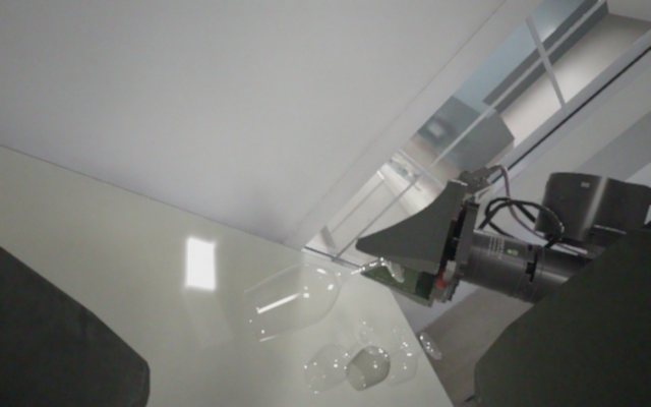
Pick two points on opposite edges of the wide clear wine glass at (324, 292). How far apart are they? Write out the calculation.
Actual size: about 4.9 cm
Opposite edges: (310, 263), (332, 308)
Apparent size = sqrt((332 - 310)^2 + (308 - 263)^2) = 50 px
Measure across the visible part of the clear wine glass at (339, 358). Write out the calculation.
Actual size: about 13.1 cm
Opposite edges: (307, 384), (374, 331)
Apparent size = sqrt((374 - 307)^2 + (384 - 331)^2) = 85 px
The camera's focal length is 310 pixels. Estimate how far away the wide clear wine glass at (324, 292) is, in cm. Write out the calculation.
Depth = focal length * actual size / apparent size = 310 * 4.9 / 50 = 30.4 cm
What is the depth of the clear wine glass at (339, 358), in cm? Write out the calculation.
Depth = focal length * actual size / apparent size = 310 * 13.1 / 85 = 47.8 cm
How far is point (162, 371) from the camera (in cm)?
35.0
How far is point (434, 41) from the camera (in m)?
0.524
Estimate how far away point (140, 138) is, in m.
0.480
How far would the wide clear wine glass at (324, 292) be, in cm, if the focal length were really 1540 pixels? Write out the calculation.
Depth = focal length * actual size / apparent size = 1540 * 4.9 / 50 = 150.9 cm
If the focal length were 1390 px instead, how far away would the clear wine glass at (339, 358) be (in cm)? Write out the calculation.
Depth = focal length * actual size / apparent size = 1390 * 13.1 / 85 = 214.2 cm
